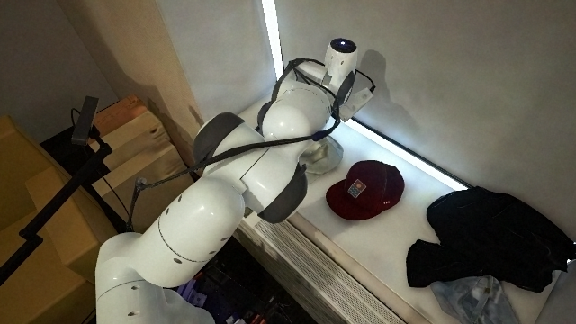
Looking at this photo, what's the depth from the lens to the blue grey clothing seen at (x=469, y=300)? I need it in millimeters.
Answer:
Approx. 850 mm.
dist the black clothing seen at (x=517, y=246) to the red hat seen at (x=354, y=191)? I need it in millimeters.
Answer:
Approx. 463 mm.
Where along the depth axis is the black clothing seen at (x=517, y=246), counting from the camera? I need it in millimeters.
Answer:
Approx. 841 mm.
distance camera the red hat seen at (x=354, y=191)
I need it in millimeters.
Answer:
Approx. 1050 mm.
